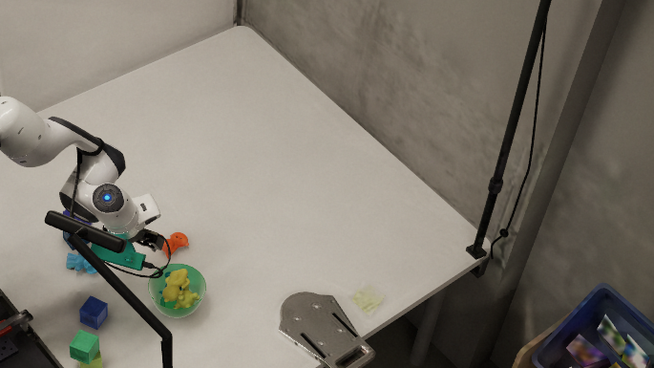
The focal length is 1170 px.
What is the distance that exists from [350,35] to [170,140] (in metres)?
0.629

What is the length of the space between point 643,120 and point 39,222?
1646 millimetres

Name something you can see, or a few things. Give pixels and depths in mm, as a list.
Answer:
- yellow rubber toy animal [176, 278]: 3060 mm
- blue block [93, 314]: 2996 mm
- pale yellow square [370, 298]: 3205 mm
- grey mounting plate [343, 350]: 3057 mm
- green block [86, 352]: 2856 mm

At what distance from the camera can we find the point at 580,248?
3293 mm

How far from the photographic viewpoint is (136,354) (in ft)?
9.831

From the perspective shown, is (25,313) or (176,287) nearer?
(25,313)

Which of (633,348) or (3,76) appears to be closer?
(633,348)

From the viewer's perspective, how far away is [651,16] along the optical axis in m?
2.750

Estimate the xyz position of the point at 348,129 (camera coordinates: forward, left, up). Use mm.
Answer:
(3653, -69, 170)

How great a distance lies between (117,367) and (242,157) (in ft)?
2.707

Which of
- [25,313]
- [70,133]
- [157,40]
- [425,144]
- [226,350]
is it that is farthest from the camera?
[157,40]

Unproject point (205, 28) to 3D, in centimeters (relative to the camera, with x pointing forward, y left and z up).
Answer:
(383.5, 39.8, 51.1)

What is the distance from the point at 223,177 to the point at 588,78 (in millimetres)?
1119

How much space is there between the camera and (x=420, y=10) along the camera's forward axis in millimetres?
3209

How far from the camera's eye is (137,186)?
338.7cm

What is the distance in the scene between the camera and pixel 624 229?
3126mm

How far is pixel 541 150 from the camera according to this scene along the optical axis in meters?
3.069

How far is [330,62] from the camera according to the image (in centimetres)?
365.3
